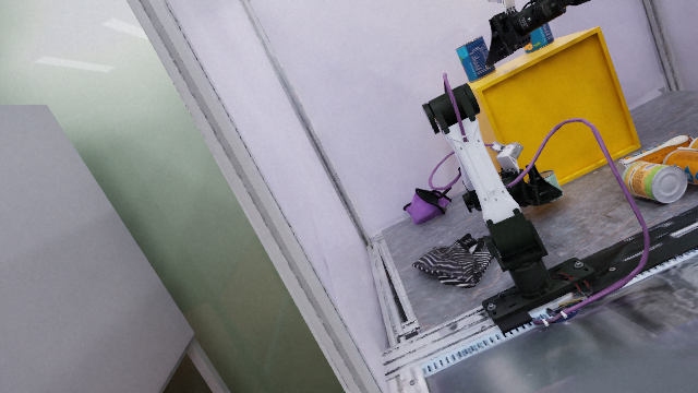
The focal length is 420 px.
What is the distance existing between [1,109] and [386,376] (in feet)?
4.371

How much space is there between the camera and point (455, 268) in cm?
94.6

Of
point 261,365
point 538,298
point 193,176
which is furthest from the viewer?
point 261,365

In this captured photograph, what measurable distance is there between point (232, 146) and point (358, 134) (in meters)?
1.091

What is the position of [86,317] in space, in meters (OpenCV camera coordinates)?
(-0.740, 0.340, 1.189)

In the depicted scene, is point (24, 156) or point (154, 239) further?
point (154, 239)

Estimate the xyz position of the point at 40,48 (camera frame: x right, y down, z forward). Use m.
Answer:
(-1.137, -0.545, 1.554)

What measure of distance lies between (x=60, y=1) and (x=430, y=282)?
63.67 inches

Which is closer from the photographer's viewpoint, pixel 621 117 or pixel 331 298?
pixel 331 298

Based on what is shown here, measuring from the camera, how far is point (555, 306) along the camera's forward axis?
29.26 inches

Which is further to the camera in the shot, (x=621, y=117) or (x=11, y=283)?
(x=621, y=117)

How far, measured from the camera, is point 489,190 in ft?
2.483

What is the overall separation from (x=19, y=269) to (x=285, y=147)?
0.766 meters

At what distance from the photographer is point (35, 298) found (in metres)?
1.062

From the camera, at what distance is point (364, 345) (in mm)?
736

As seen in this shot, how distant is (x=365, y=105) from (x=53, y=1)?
46.80 inches

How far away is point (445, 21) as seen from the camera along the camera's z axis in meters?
1.430

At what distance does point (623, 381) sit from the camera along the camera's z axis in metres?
0.542

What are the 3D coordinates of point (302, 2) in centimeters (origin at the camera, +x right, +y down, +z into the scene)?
(-15.4, -64.5, 140.3)

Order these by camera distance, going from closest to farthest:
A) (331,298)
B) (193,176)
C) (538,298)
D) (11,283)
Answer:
(331,298) → (538,298) → (11,283) → (193,176)

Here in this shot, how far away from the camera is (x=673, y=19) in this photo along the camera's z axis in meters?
1.389

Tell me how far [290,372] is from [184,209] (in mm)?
858

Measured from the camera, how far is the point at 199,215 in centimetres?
171.0
